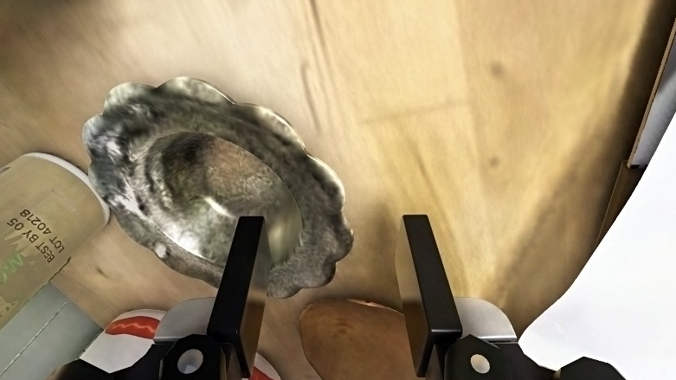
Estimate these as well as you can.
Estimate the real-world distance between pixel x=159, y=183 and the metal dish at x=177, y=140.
~0.8 inches
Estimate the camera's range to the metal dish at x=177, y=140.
~4.8 inches
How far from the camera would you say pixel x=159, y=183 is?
~5.3 inches
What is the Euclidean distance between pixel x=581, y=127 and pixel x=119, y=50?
~5.6 inches
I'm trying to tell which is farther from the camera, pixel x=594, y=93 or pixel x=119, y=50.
pixel x=119, y=50
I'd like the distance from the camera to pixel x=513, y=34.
~3.6 inches
